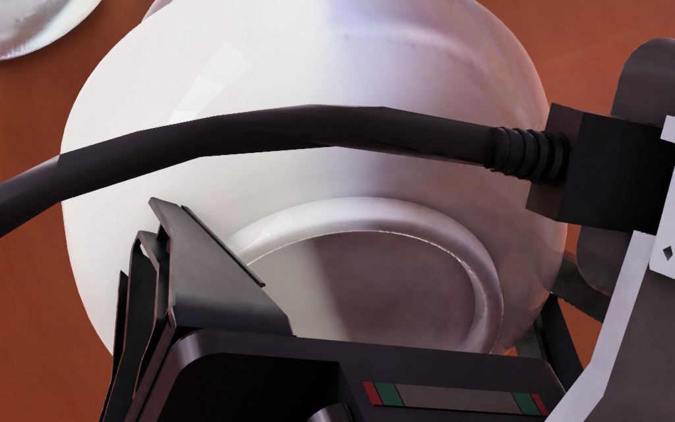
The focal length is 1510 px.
Does the gap between the lens and the spot at (419,61) exceed 500 millimetres? Reply YES or NO.
NO
What's the distance between the spot at (420,345) and the spot at (559,414) in millimeters?
106 millimetres
In terms of depth, which comes first from the camera: the spot at (134,161) or the spot at (128,316)?
the spot at (134,161)
Please tell me whether the spot at (322,81) or the spot at (559,414) is farther from the camera.
the spot at (322,81)
